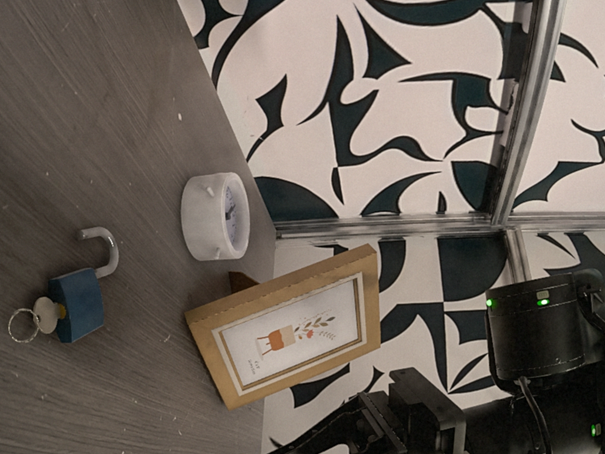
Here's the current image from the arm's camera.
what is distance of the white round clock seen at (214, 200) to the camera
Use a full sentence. Measured from the camera, the white round clock seen at (214, 200) is 15.7 inches away.
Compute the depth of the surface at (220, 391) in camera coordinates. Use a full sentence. The camera's distance to the surface at (220, 391) comes out to 17.3 inches.
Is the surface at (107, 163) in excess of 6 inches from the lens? Yep.
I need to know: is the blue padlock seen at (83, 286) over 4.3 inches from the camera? Yep.
